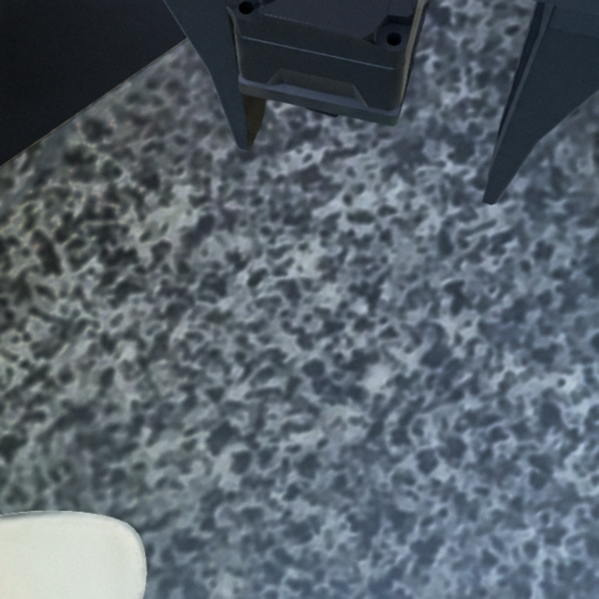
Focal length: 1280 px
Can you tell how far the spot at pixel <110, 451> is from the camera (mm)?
approx. 431 mm
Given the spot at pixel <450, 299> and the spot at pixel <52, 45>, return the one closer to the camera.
the spot at pixel <450, 299>
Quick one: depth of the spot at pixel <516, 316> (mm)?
approx. 431 mm
